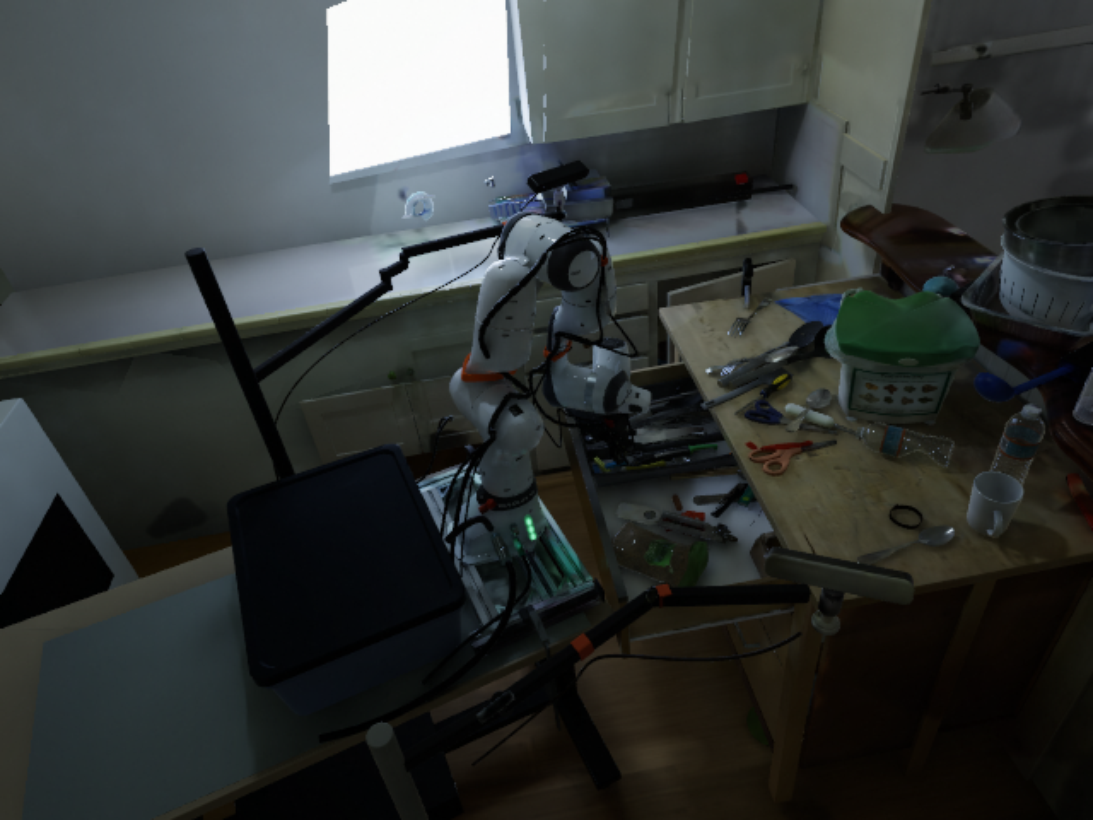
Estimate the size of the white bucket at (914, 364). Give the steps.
Real size ≈ 27.6 cm
Edges: (898, 423), (904, 297)
Apparent size = √((904 - 898)² + (423 - 297)²) = 126 px
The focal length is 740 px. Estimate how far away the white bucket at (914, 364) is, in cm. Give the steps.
Distance = focal length · real size / apparent size = 740 · 27.6 / 126 = 162.1 cm
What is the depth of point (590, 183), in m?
2.506
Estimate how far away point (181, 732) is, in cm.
138.0
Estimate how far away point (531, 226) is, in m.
1.340
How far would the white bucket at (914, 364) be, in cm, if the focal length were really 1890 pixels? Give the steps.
Distance = focal length · real size / apparent size = 1890 · 27.6 / 126 = 414.0 cm
